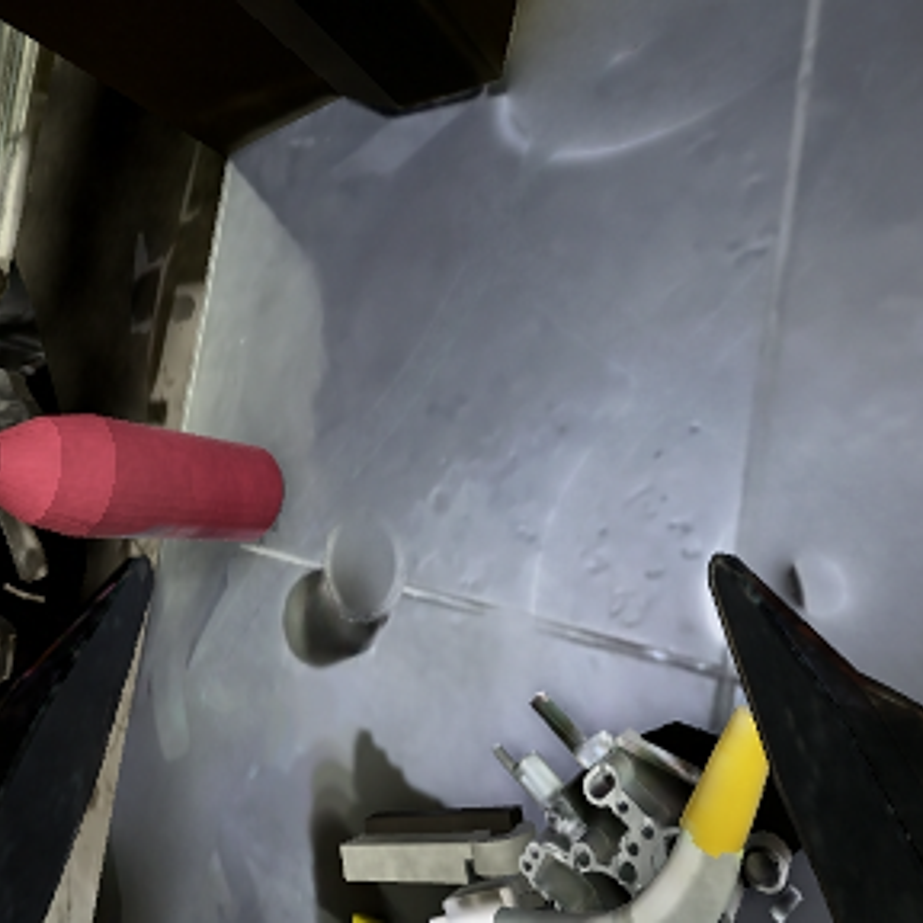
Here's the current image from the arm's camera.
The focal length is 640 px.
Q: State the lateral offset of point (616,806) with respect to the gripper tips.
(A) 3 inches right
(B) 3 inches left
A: (A) 3 inches right
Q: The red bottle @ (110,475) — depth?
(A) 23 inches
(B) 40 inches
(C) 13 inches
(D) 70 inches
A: (C) 13 inches
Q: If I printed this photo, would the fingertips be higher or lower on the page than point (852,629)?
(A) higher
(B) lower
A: (A) higher
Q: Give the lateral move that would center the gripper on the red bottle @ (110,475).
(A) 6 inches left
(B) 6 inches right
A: (A) 6 inches left
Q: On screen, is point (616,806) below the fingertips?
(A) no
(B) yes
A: (B) yes
